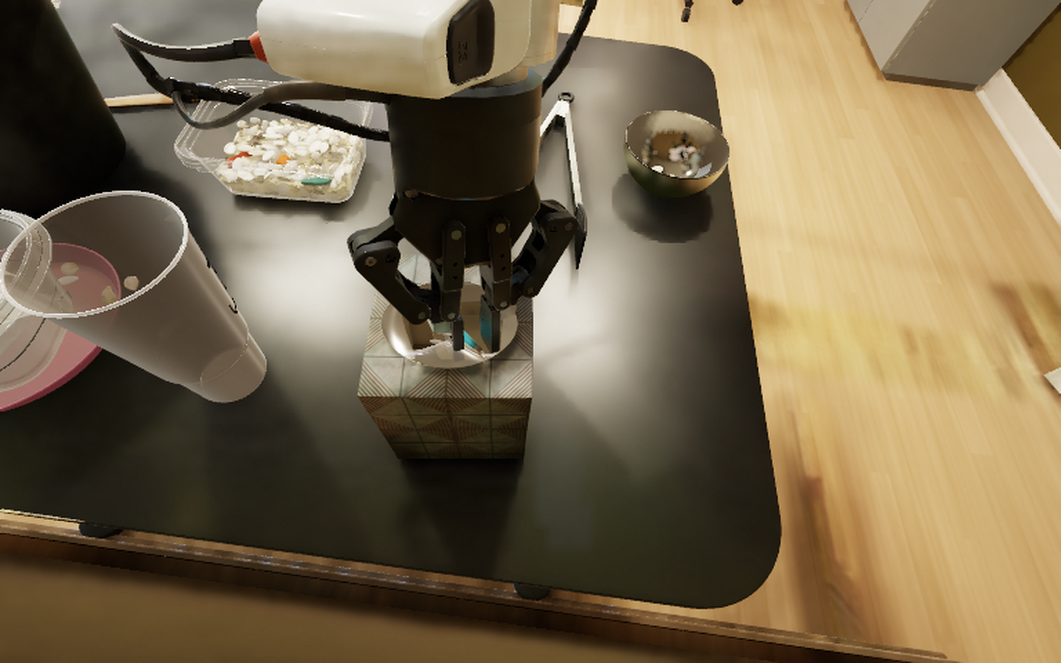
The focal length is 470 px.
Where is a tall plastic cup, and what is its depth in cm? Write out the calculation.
Location: (155, 308)
Edges: (115, 354), (183, 214)
Size in the image = √((183 − 115)² + (354 − 214)²) = 156 px
Real size ≈ 10.1 cm
Depth = focal length × real size / size in the image = 470 × 10.1 / 156 = 30.4 cm
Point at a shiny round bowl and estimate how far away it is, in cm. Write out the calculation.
Location: (705, 155)
Edges: (624, 154), (729, 154)
Size in the image = 729 − 624 = 105 px
Real size ≈ 12.6 cm
Depth = focal length × real size / size in the image = 470 × 12.6 / 105 = 56.4 cm
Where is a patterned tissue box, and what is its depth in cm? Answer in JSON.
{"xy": [478, 423], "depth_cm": 33.4}
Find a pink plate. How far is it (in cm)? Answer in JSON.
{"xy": [86, 351], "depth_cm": 43.2}
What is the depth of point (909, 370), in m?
1.304
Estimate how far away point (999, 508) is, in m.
1.120
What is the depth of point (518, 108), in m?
0.207
